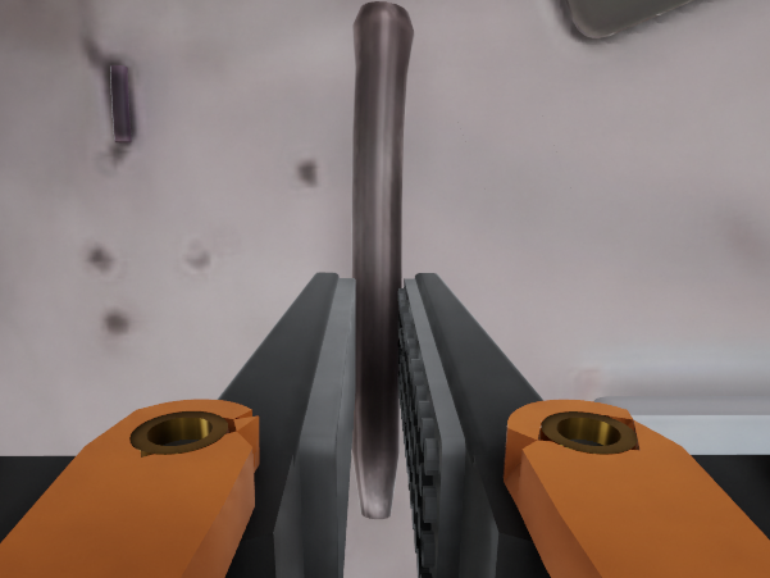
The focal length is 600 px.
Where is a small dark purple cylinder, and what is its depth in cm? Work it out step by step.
Location: (118, 123)
Edges: (118, 65), (122, 143)
Apparent size = √((122 − 118)² + (143 − 65)²) = 78 px
Physical size ≈ 2.0 cm
Distance from the camera = focal length × physical size ÷ apparent size = 600 × 2.0 ÷ 78 = 15.4 cm
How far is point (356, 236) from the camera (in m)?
0.11
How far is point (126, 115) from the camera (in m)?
0.16
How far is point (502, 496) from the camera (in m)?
0.04
